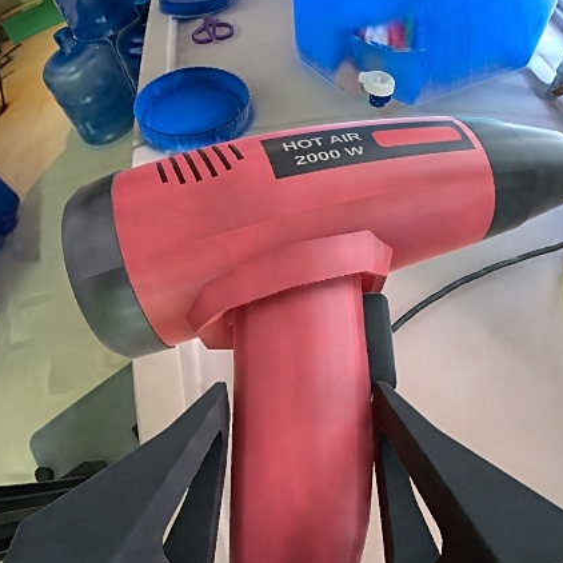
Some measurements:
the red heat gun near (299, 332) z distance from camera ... 0.110m
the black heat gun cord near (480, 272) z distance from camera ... 0.294m
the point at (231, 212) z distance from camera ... 0.114m
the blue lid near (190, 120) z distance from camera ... 0.375m
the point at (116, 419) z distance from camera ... 0.730m
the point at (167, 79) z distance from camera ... 0.382m
